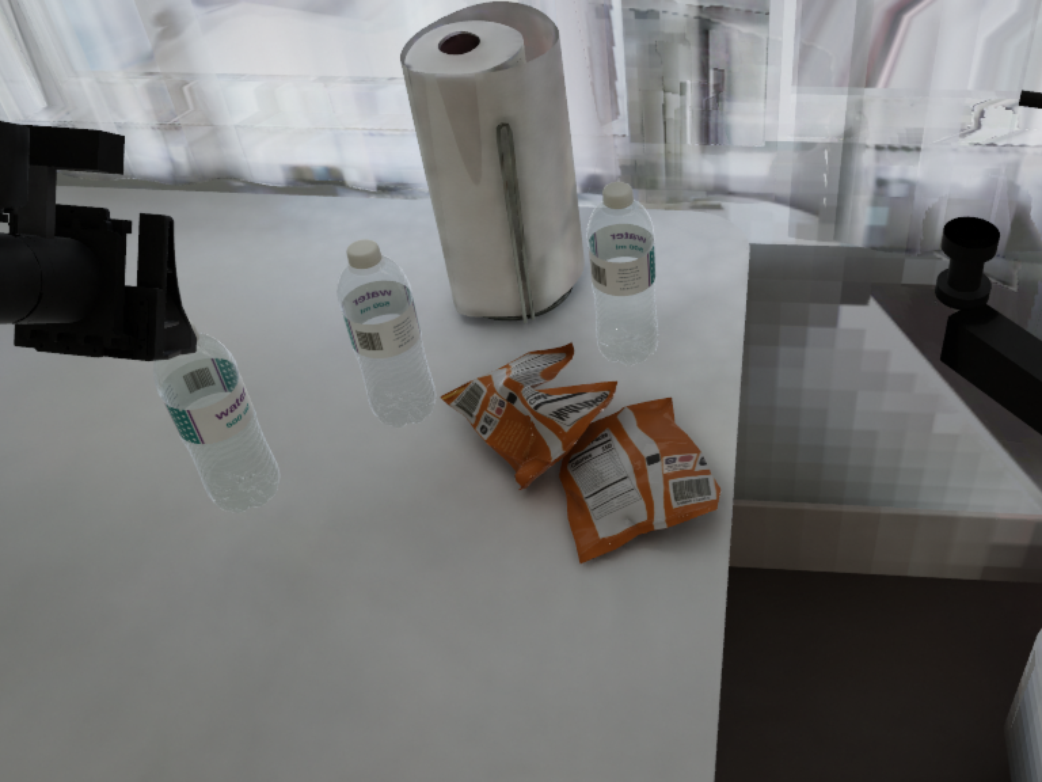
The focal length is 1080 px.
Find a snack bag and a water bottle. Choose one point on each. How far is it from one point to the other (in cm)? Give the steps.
Snack bag: at (645, 460), depth ≈ 96.2 cm
Water bottle: at (634, 304), depth ≈ 104.3 cm
Gap in the image plane ≈ 14.7 cm
Depth gap = 104.3 − 96.2 = 8.1 cm
Distance = √(gap in the image plane² + depth gap²) = √(14.7² + 8.1²) = 16.8 cm
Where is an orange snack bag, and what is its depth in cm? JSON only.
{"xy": [510, 432], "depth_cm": 99.5}
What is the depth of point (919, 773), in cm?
161.1
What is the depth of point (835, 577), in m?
1.874
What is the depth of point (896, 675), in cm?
173.2
